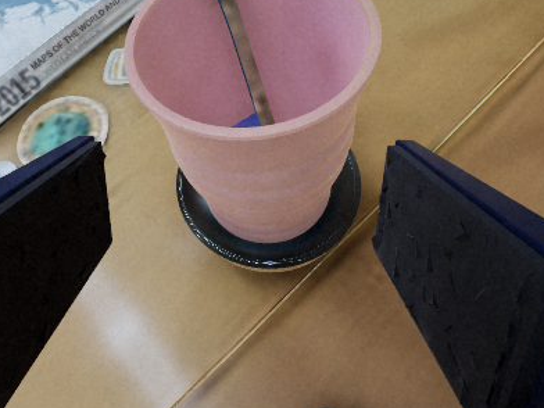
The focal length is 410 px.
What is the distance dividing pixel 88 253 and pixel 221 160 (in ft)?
0.179

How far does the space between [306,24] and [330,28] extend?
0.040 feet

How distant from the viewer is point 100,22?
0.283m

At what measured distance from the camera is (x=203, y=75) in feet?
0.565

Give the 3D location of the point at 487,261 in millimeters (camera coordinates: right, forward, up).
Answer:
(26, 54, -7)

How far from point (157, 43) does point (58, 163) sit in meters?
0.085

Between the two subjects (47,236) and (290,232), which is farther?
(290,232)

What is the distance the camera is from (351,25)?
13.9 cm

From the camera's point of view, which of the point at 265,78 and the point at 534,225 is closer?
the point at 534,225

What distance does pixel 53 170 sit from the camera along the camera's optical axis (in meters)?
0.068

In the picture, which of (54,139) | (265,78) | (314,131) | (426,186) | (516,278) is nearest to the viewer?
(516,278)

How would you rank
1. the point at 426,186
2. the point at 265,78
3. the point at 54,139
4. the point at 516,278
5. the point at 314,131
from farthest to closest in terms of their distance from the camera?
1. the point at 54,139
2. the point at 265,78
3. the point at 314,131
4. the point at 426,186
5. the point at 516,278

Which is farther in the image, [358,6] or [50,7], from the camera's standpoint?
[50,7]

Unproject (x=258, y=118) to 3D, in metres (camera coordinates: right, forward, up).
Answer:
(-0.006, 0.168, 0.035)

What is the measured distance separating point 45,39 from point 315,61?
0.654ft

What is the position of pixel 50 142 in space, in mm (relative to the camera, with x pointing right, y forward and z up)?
(-147, 258, 41)

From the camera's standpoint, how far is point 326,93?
0.175m

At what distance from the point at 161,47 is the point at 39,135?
6.50 inches

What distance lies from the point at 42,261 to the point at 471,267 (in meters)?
0.061

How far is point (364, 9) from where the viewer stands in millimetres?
128

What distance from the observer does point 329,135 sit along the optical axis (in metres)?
0.127

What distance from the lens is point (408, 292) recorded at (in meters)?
0.078

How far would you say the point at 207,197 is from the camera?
0.527 ft
